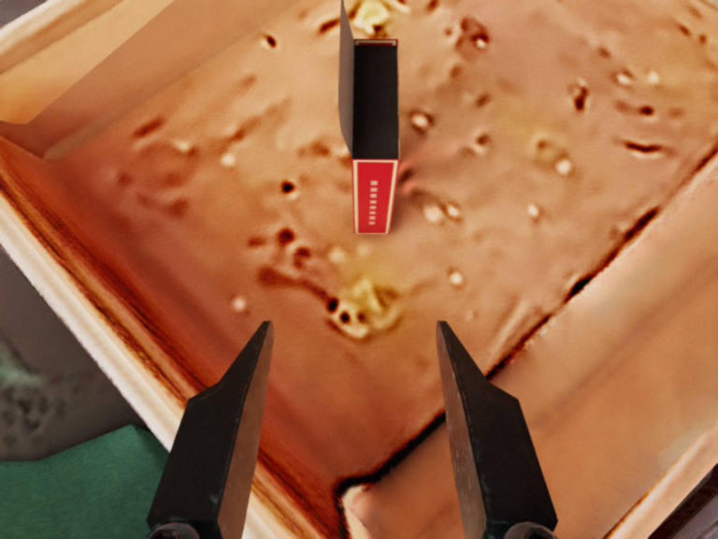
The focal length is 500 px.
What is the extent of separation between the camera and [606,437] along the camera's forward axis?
20.6 cm

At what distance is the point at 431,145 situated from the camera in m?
0.285

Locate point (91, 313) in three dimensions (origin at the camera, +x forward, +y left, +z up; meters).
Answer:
(0.199, 0.106, -0.017)

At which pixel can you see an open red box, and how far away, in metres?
(369, 106), 0.206 metres

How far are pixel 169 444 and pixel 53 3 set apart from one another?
226mm

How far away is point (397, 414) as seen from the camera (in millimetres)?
239

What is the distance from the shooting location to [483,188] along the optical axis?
27.6 cm

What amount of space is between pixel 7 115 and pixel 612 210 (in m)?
0.323

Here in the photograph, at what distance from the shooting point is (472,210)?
0.892 ft

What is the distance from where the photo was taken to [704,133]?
287 millimetres

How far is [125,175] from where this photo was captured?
279mm

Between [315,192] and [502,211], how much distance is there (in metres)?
0.102

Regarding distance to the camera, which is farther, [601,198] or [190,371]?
[601,198]

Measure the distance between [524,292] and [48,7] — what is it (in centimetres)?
28.0

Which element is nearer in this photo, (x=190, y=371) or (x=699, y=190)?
(x=190, y=371)

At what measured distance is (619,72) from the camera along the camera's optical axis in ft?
0.984

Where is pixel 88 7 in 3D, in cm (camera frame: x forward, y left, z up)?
(25.7, 13.9, 13.4)

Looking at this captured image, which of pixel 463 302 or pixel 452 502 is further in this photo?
pixel 463 302
